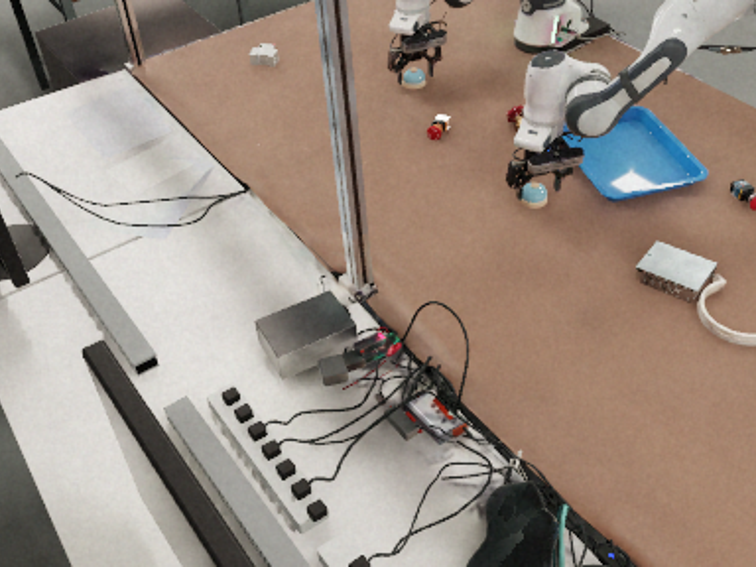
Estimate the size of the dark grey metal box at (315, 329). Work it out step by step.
Real size ≈ 18.6 cm
Edge pixels: (263, 352), (350, 315)
Size in the image = √((350 - 263)² + (352 - 315)²) = 95 px
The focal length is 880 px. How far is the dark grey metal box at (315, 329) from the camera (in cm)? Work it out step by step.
Depth = focal length × real size / size in the image = 880 × 18.6 / 95 = 172.3 cm
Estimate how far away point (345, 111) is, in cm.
155.1
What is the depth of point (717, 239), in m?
1.90
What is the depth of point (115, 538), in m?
1.48
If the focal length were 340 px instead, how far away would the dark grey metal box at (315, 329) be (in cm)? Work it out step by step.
Depth = focal length × real size / size in the image = 340 × 18.6 / 95 = 66.6 cm
